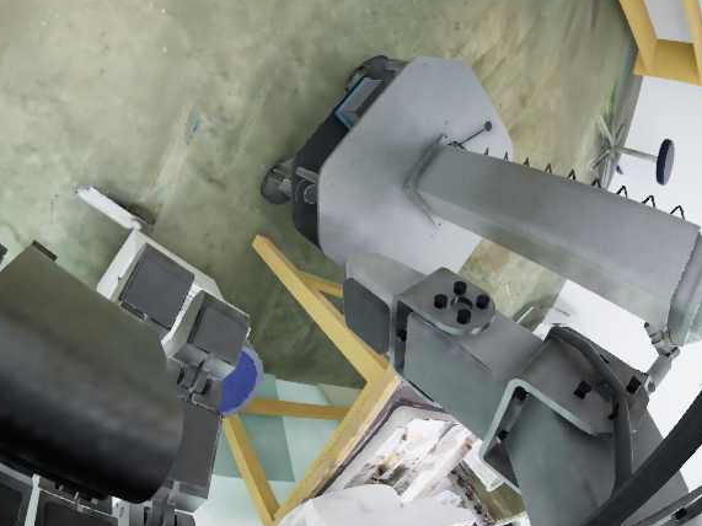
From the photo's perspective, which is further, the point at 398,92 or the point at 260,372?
the point at 260,372

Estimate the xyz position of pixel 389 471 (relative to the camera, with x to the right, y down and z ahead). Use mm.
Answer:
(83, 407, 690)

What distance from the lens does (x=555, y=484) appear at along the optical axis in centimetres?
7.1

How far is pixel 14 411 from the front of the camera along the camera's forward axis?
2.1cm

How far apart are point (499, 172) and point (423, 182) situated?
193mm

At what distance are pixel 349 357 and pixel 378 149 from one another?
0.44 m

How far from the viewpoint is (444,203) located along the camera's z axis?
0.85m

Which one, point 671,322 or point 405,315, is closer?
point 405,315

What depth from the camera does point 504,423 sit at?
9.5 centimetres

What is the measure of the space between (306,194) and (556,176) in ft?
1.86

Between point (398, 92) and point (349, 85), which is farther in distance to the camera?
point (349, 85)

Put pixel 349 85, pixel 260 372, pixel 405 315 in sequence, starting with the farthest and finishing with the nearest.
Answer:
pixel 349 85, pixel 260 372, pixel 405 315

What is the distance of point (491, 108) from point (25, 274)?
3.624ft

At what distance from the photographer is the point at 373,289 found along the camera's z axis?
0.12 metres

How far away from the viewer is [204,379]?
13.6 cm

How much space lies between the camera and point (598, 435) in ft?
0.21

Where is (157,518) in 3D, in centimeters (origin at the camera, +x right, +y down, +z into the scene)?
(-5.9, 8.3, 9.5)

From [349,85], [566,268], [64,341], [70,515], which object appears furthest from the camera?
[349,85]

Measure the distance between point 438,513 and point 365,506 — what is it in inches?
6.50

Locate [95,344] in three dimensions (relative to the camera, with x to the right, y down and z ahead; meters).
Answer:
(-0.025, 0.008, 0.032)

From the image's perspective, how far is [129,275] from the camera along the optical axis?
11.9 cm

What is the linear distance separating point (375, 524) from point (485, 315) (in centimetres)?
61.1

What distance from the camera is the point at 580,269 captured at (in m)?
0.60
